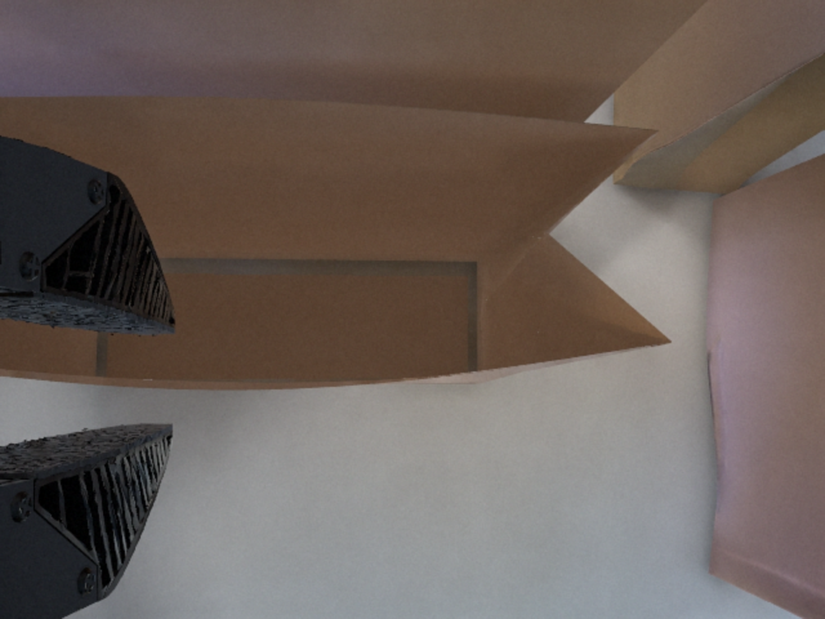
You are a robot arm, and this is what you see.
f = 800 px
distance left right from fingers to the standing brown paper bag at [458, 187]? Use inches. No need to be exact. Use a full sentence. The lateral offset of the standing brown paper bag at [458, 187] from the gripper fingertips is 3 in to the right.
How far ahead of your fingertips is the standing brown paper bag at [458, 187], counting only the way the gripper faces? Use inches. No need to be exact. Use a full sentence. Along where the gripper points, the separation between its tips and the standing brown paper bag at [458, 187] is 3 in.
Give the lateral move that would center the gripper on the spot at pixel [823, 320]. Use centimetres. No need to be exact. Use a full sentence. Measured left/right from the fingertips, the spot at pixel [823, 320] sits 22 cm to the right.
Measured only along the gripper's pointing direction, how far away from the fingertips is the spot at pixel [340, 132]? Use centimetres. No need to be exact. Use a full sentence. Moving straight along its axis, the tool tip reaches the level of the spot at pixel [340, 132] after 2 cm.
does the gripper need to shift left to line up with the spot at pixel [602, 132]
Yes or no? no
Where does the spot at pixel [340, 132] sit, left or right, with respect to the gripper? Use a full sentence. To grasp the spot at pixel [340, 132], the jaws have to slide right.
